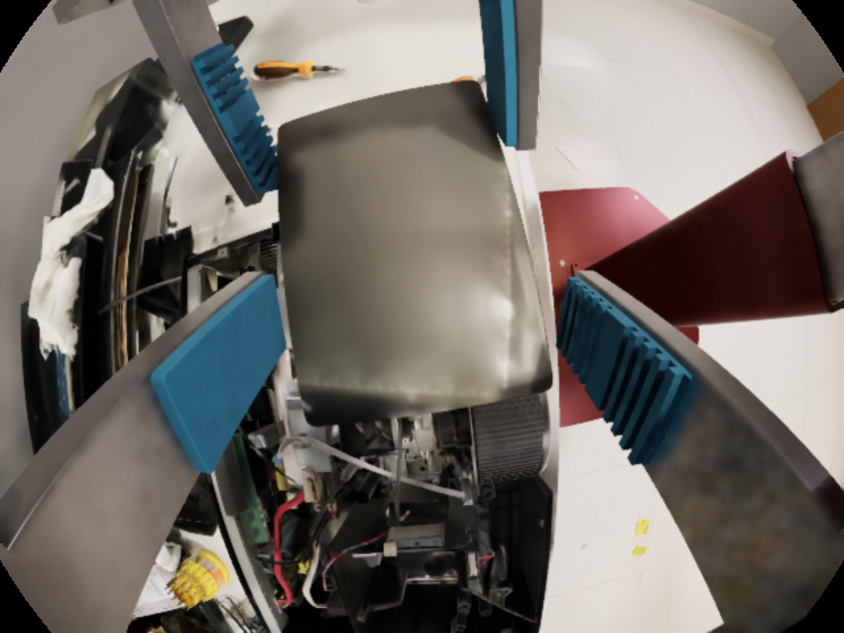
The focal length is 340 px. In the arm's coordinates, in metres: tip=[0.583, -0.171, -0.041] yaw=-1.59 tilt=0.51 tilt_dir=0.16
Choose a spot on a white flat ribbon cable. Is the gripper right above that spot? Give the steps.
White flat ribbon cable: at (334, 451)
Where the gripper would land: (422, 312)
Offset right in the image ≈ -0.054 m
Offset up in the image ≈ -0.067 m
Image right, in the arm's axes = (cos(yaw), sin(yaw)) = (cos(-1.59), sin(-1.59)) = (-0.019, -1.000)
Image up, in the arm's axes = (-sin(yaw), cos(yaw)) = (1.000, -0.019)
Move = offset right * image right + offset up * image up = -0.054 * (-0.019, -1.000) + (-0.067) * (1.000, -0.019) = (-0.066, 0.055) m
Target = tip + move = (0.583, -0.171) + (-0.066, 0.055) = (0.517, -0.116) m
Distance to move = sqrt((-0.066)^2 + 0.055^2) = 0.086 m
Lined up (within 0.02 m)? 0.086 >= 0.02, so no
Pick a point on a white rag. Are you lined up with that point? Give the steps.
White rag: at (52, 285)
Where the gripper would land: (422, 312)
Offset right in the image ≈ -0.336 m
Offset up in the image ≈ 0.033 m
Image right, in the arm's axes = (cos(yaw), sin(yaw)) = (cos(-1.59), sin(-1.59)) = (-0.019, -1.000)
Image up, in the arm's axes = (-sin(yaw), cos(yaw)) = (1.000, -0.019)
Move = offset right * image right + offset up * image up = -0.336 * (-0.019, -1.000) + 0.033 * (1.000, -0.019) = (0.039, 0.335) m
Target = tip + move = (0.583, -0.171) + (0.039, 0.335) = (0.622, 0.164) m
Distance to move = sqrt(0.039^2 + 0.335^2) = 0.337 m
Lined up (within 0.02 m)? 0.337 >= 0.02, so no
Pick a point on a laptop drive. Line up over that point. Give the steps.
Laptop drive: at (358, 195)
Where the gripper would land: (422, 312)
Offset right in the image ≈ -0.019 m
Offset up in the image ≈ 0.035 m
Image right, in the arm's axes = (cos(yaw), sin(yaw)) = (cos(-1.59), sin(-1.59)) = (-0.019, -1.000)
Image up, in the arm's axes = (-sin(yaw), cos(yaw)) = (1.000, -0.019)
Move = offset right * image right + offset up * image up = -0.019 * (-0.019, -1.000) + 0.035 * (1.000, -0.019) = (0.035, 0.018) m
Target = tip + move = (0.583, -0.171) + (0.035, 0.018) = (0.618, -0.153) m
Distance to move = sqrt(0.035^2 + 0.018^2) = 0.039 m
Already lined up (within 0.02 m)? 0.039 >= 0.02, so no
